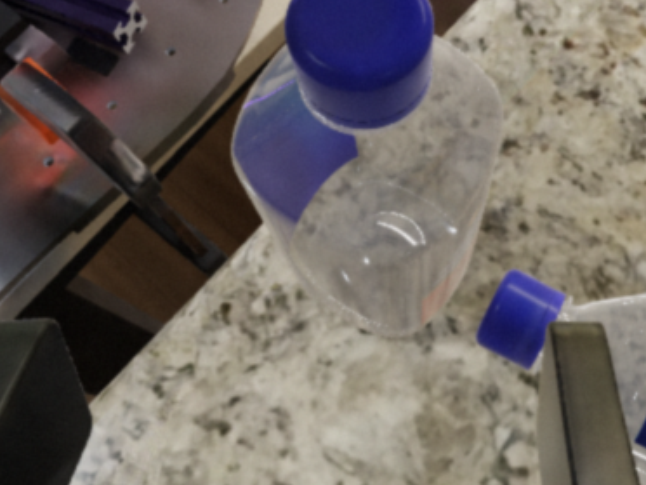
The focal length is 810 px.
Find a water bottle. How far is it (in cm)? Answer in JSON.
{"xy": [408, 204], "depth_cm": 19.3}
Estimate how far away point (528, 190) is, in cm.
34.0
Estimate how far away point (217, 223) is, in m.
1.23
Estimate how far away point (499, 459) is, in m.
0.30
